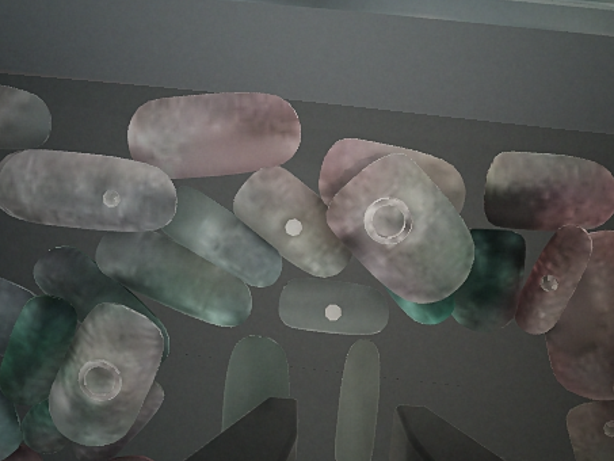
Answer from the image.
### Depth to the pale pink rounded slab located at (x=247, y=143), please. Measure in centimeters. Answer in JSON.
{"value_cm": 11.2}

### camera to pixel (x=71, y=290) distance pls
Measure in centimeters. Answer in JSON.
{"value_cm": 11.9}

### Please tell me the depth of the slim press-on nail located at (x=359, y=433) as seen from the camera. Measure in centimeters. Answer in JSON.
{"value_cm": 12.1}

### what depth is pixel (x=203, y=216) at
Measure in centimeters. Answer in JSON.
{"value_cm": 11.6}

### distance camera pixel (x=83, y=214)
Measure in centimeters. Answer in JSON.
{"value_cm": 11.4}

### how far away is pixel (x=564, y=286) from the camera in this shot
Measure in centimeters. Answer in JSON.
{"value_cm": 11.0}

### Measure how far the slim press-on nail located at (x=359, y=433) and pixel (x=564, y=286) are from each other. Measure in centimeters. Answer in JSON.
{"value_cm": 3.7}

